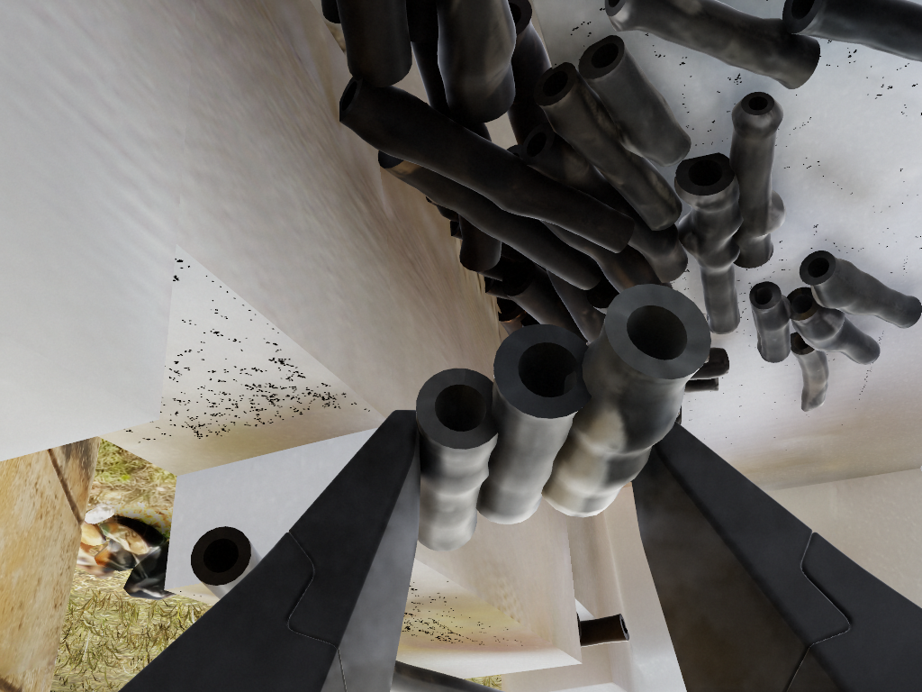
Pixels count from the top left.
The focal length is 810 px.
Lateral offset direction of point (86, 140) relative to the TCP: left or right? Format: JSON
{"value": "left"}
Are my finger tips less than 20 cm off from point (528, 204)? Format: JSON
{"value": true}
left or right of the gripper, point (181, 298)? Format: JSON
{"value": "left"}
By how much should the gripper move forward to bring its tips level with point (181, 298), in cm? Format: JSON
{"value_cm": 1.5}
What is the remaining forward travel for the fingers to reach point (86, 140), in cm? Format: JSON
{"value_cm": 0.6}
